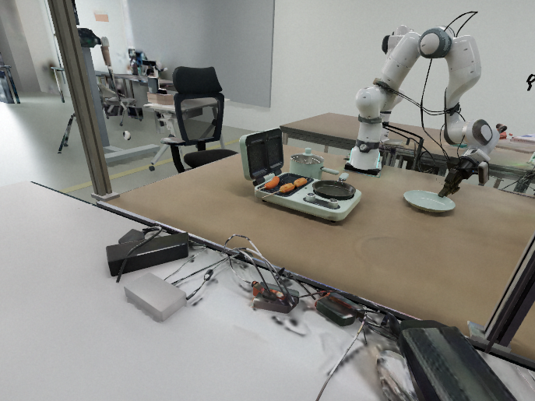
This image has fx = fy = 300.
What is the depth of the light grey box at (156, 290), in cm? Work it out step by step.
Real span ≈ 7.0 cm
Edge pixels: (144, 309), (164, 281)
Apparent span = √((164 - 144)² + (309 - 281)²) = 34 px
Distance from the camera = focal length · real span / apparent span = 300 · 7.0 / 34 = 61.8 cm
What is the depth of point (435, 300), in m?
0.70
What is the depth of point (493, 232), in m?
1.05
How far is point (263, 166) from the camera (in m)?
1.17
